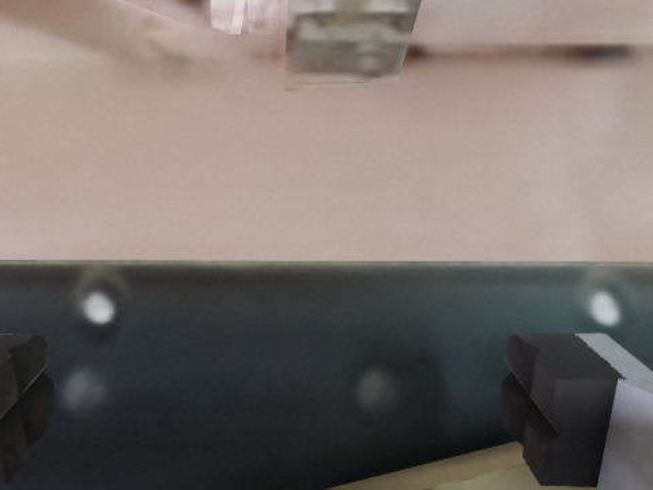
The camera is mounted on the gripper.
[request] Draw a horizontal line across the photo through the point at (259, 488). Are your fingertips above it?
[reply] yes
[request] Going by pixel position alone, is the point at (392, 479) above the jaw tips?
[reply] no
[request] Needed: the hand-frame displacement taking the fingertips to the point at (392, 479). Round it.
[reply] right: 2cm; down: 3cm; forward: 1cm
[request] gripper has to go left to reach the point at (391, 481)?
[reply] no
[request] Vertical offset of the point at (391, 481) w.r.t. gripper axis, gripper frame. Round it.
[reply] down: 3cm
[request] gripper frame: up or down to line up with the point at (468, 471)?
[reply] down
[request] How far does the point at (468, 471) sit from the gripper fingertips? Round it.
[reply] 5cm
